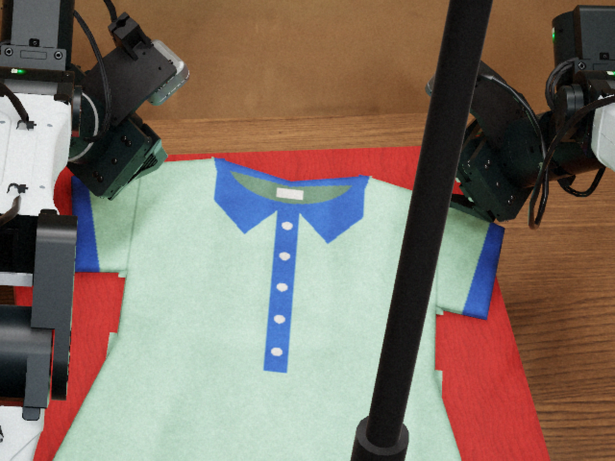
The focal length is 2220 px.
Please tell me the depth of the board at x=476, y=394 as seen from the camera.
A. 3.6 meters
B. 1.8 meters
B.
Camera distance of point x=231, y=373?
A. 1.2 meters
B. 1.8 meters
B.
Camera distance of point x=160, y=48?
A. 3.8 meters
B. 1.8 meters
B.
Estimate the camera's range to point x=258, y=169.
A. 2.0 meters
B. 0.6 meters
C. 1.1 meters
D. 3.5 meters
A.
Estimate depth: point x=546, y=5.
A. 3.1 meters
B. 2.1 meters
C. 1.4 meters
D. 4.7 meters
B.
